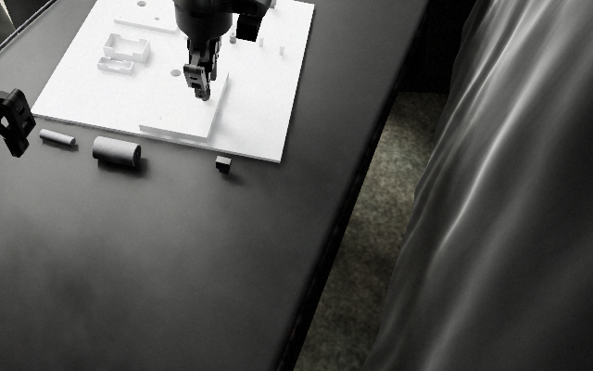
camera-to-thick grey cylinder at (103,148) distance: 74.7 cm
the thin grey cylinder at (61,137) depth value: 76.9 cm
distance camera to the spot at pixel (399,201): 170.1 cm
